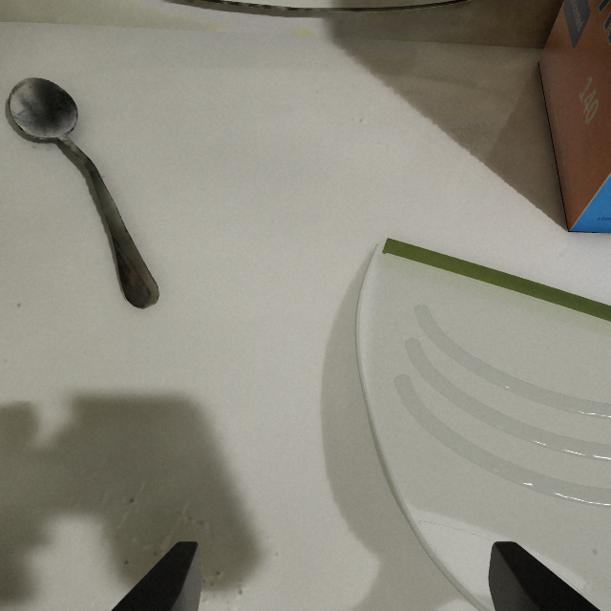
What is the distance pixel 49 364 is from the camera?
0.268 metres

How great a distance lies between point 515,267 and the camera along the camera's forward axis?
313 mm

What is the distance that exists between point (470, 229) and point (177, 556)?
27.4cm

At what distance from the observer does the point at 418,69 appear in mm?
399

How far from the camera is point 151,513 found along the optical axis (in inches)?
9.30

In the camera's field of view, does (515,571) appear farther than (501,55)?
No

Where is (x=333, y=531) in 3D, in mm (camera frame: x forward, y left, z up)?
(236, -12, -98)

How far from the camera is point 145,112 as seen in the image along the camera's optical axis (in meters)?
0.361

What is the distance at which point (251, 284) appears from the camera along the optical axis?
297 millimetres

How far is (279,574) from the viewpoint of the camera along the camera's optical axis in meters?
0.227

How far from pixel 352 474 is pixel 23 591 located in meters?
0.144

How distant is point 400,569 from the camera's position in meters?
0.230

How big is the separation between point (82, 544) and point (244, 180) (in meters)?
0.214

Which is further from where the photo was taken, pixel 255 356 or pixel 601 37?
pixel 601 37

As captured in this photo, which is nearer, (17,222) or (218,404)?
(218,404)

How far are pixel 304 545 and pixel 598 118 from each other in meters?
0.273

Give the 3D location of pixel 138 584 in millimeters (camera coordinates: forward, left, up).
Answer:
(89, 27, -45)
